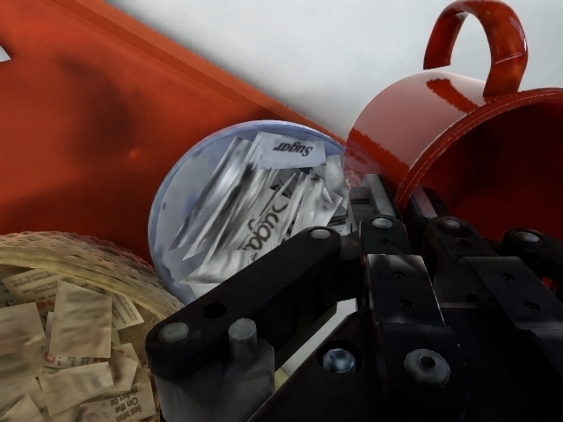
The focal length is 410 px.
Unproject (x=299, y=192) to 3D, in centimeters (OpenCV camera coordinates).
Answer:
(1.1, -1.1, 24.8)

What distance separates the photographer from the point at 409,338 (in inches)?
2.62

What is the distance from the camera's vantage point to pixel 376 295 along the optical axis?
0.263 feet

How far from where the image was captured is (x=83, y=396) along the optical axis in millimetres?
312

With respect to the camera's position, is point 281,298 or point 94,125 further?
point 94,125

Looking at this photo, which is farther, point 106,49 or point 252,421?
point 106,49

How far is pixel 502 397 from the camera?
0.067 metres

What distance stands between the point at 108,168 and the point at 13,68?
3.32 inches

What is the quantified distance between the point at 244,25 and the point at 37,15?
0.420 ft

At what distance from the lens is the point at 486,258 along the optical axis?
0.092m

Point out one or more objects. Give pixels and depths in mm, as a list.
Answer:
- brown sachet (86,332): 292 mm

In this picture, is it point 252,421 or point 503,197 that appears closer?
point 252,421

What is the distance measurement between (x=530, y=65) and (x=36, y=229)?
0.397m

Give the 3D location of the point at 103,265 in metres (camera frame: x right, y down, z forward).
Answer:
(-0.099, 0.030, 0.229)

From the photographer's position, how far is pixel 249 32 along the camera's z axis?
276 millimetres

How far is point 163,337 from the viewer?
3.05 inches

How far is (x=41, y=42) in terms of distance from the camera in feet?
0.852
